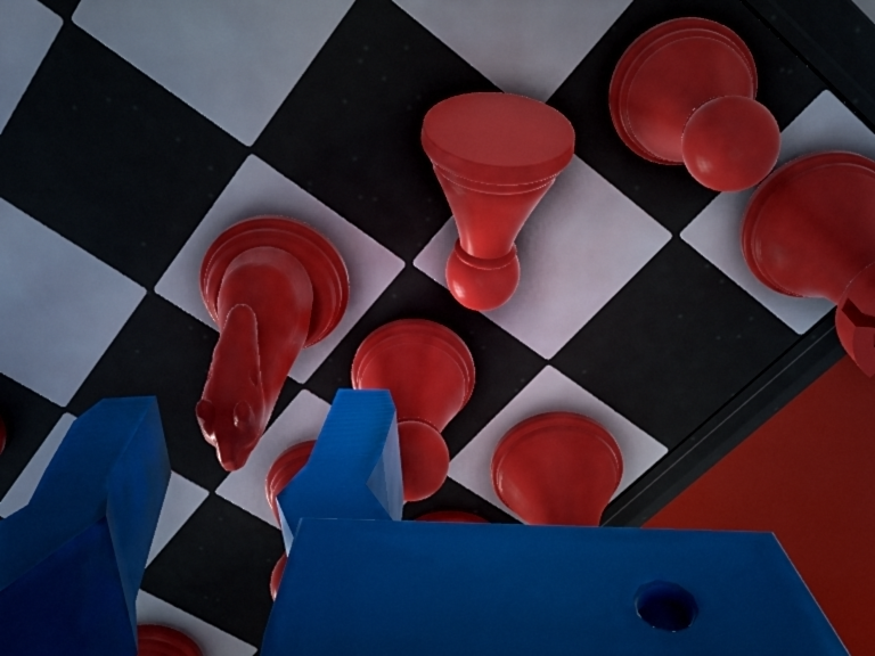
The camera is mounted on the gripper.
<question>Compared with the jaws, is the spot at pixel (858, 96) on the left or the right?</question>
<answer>It's right for the spot at pixel (858, 96).</answer>
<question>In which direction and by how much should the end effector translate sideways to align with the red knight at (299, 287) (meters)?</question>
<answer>That's 0.007 meters left.</answer>
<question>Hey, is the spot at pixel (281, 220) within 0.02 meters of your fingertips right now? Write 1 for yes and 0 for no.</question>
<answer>0</answer>
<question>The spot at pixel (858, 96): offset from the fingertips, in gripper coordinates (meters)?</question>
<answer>In the end effector's own frame, reaching the spot at pixel (858, 96) takes a move of 0.052 meters right, 0.021 meters up and 0.031 meters forward.</answer>
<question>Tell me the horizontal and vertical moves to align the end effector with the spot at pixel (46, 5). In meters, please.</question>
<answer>The offset is 0.031 meters left and 0.030 meters up.</answer>
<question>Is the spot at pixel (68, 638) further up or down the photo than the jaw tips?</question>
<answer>In the photo, the spot at pixel (68, 638) appears further down.</answer>
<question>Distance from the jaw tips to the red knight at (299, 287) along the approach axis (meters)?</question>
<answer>Around 0.020 meters to go.</answer>
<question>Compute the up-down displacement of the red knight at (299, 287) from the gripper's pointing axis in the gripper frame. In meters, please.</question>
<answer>Move 0.004 meters up.</answer>
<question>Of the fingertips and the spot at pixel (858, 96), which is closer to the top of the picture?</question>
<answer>The spot at pixel (858, 96) is nearer the top of the picture than the fingertips.</answer>
